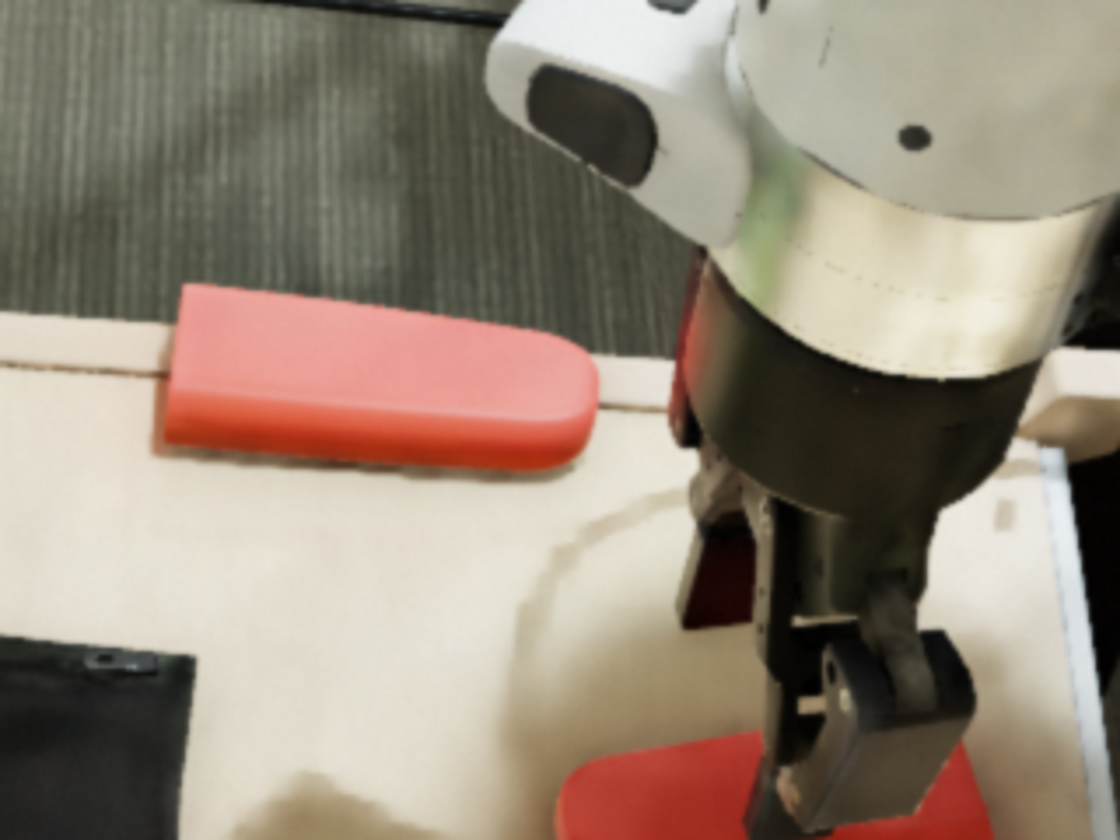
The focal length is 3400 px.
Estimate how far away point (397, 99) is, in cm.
200.4
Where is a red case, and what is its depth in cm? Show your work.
Pixel: (439, 390)
Edges: (171, 363), (598, 410)
Apparent span = √((598 − 171)² + (410 − 363)²) = 430 px
Real span ≈ 11.4 cm
Depth = focal length × real span ÷ apparent span = 3400 × 11.4 ÷ 430 = 90.1 cm
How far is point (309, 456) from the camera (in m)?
0.91
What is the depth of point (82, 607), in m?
0.87
